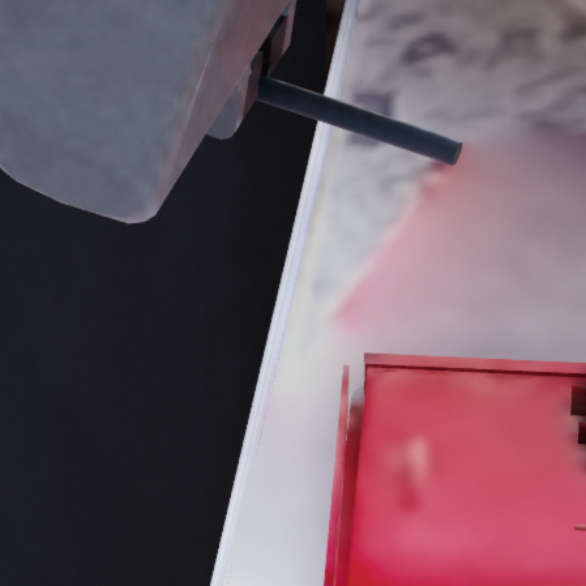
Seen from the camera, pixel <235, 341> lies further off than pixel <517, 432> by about 40.2 cm.
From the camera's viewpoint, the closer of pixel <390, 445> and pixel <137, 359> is pixel <390, 445>.
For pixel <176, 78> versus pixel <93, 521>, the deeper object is pixel <93, 521>.
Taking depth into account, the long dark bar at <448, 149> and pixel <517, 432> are 13.8 cm apart.
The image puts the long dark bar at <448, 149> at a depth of 93.8 cm.
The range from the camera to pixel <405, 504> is 103.4 cm.
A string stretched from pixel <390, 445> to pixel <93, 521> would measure 47.0 cm.
